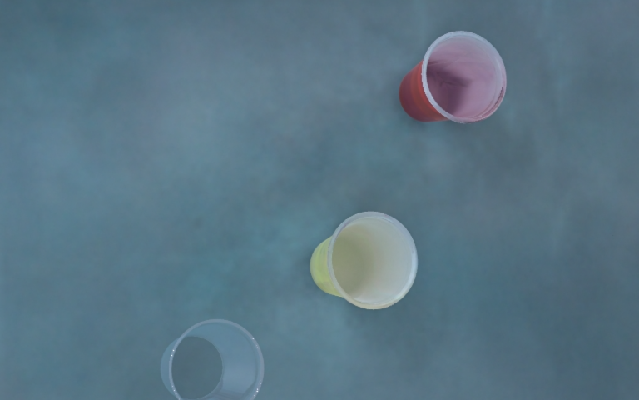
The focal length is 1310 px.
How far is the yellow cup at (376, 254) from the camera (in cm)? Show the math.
Physical size: about 7.8 cm
Opposite edges: (335, 295), (405, 228)
Size in the image = sqrt((405 - 335)^2 + (295 - 228)^2) = 97 px
Distance = focal length * physical size / size in the image = 1310 * 7.8 / 97 = 105.3 cm
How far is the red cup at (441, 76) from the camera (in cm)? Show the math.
Physical size: about 8.8 cm
Opposite edges: (404, 75), (506, 78)
Size in the image = sqrt((506 - 404)^2 + (78 - 75)^2) = 102 px
Distance = focal length * physical size / size in the image = 1310 * 8.8 / 102 = 113.0 cm
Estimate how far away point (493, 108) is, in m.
1.051
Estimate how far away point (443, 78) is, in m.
1.125
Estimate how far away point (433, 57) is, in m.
1.093
